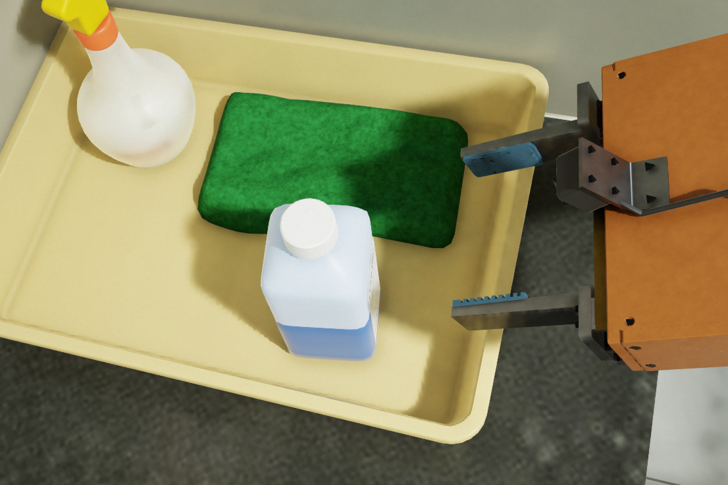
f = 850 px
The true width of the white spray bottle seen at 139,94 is 3.7 in.
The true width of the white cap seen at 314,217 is 1.3 in.
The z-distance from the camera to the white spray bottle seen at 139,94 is 25.9 in.
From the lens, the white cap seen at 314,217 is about 19.7 in away.
